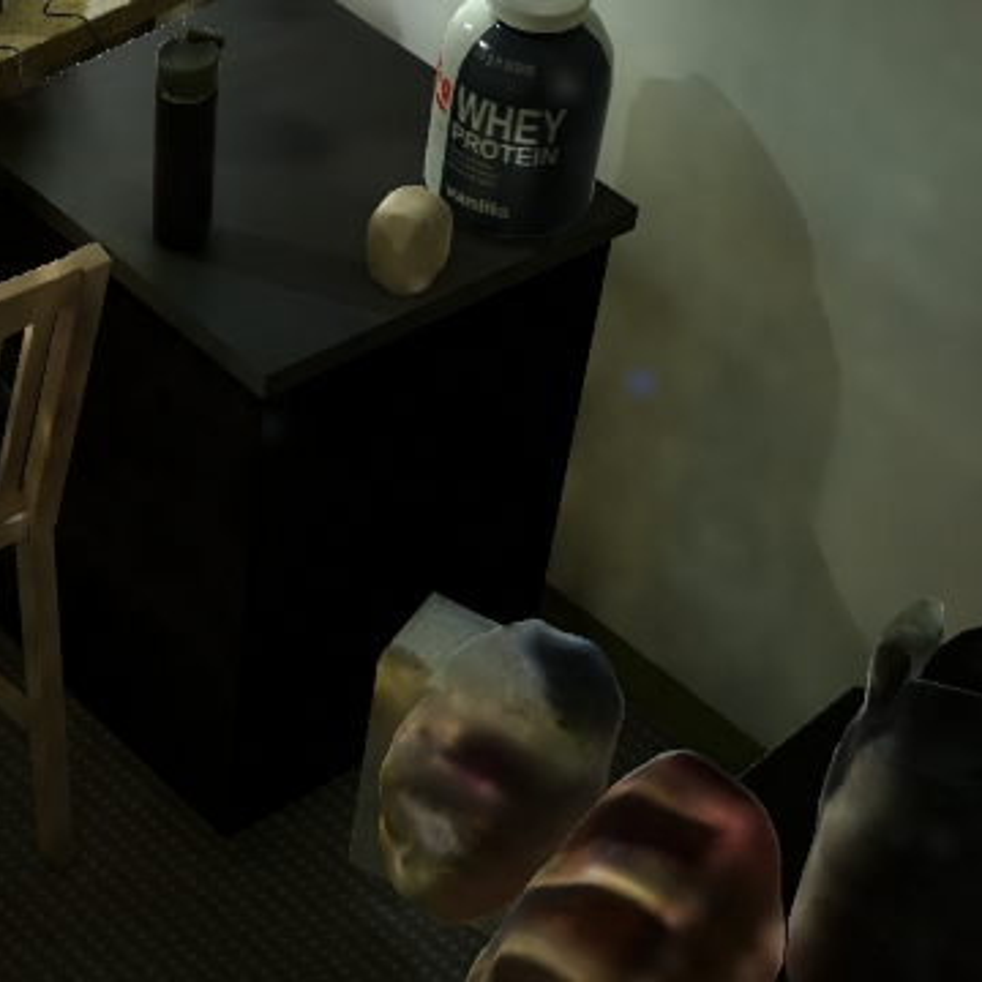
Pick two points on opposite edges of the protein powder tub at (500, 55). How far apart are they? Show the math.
Actual size ~ 19.6 cm
Edges: (434, 104), (605, 126)
Apparent size = sqrt((605 - 434)**2 + (126 - 104)**2) = 172 px
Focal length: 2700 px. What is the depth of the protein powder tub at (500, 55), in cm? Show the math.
Depth = focal length * actual size / apparent size = 2700 * 19.6 / 172 = 307.7 cm
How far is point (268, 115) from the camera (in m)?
3.255
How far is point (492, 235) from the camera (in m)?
3.140
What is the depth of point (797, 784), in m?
3.190
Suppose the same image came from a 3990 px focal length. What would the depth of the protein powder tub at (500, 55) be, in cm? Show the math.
Depth = focal length * actual size / apparent size = 3990 * 19.6 / 172 = 454.7 cm
